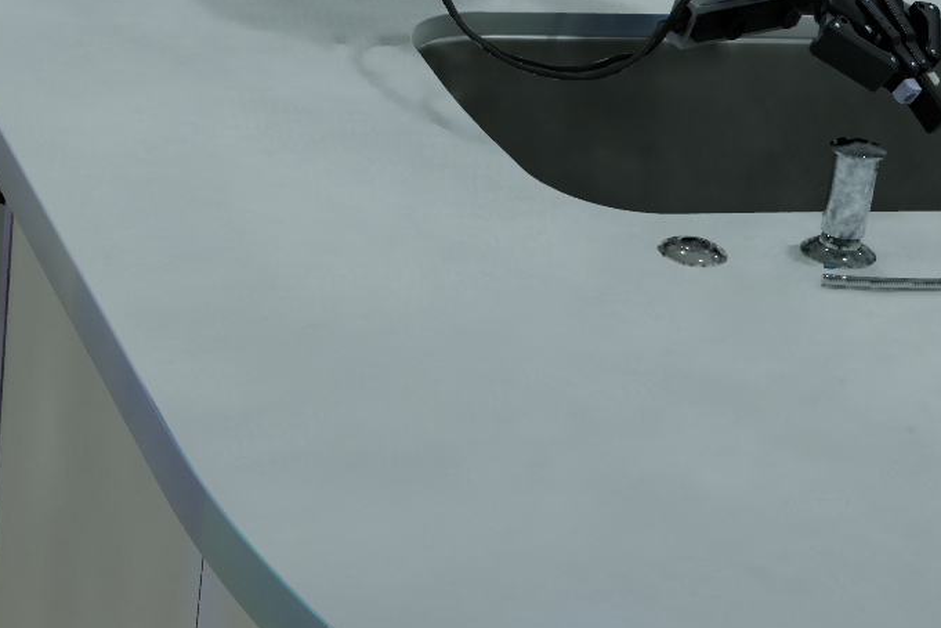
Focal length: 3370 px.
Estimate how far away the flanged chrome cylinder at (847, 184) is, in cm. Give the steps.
Real size ≈ 6.8 cm
Edges: (834, 237), (860, 138)
Apparent size = sqrt((860 - 834)^2 + (237 - 138)^2) = 102 px
Depth = focal length * real size / apparent size = 3370 * 6.8 / 102 = 224.7 cm
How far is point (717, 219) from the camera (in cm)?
229.8
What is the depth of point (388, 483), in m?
1.869
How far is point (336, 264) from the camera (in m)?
2.136
